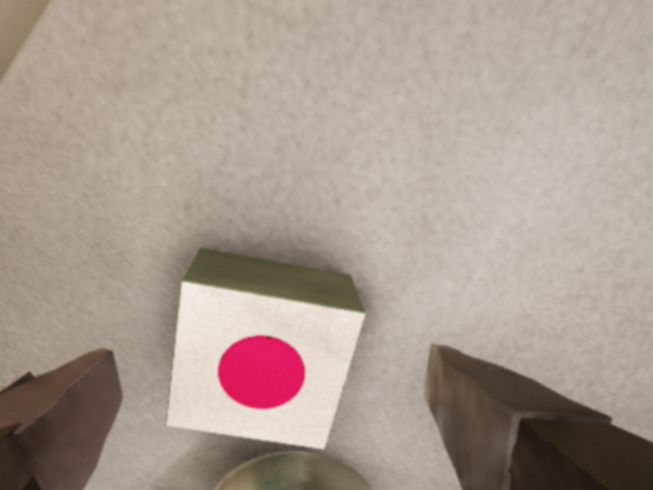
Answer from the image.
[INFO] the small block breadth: 4 centimetres
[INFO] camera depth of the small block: 8 centimetres
